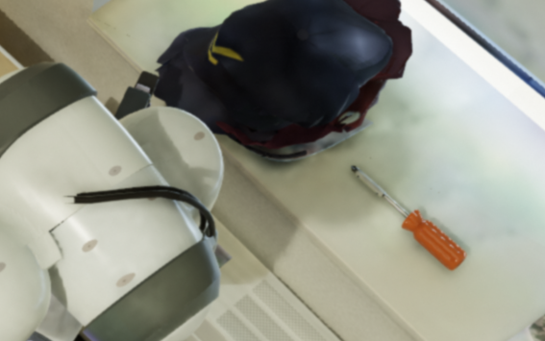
the orange screwdriver seen at (439, 251) z distance from camera (m): 1.48
depth at the dark blue cap seen at (320, 61) (m): 1.42
camera depth of the point at (374, 317) (m): 1.52
